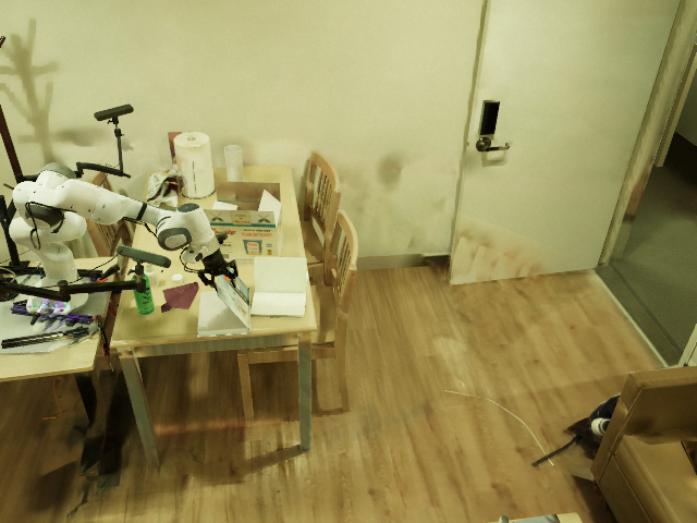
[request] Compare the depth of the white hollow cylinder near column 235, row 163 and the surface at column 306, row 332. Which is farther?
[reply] white hollow cylinder near column 235, row 163
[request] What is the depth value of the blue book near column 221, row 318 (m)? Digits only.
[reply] 2.40
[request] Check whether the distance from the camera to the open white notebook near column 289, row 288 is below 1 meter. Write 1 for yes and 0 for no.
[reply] 0
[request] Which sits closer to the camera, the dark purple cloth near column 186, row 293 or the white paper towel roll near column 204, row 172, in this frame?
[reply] dark purple cloth
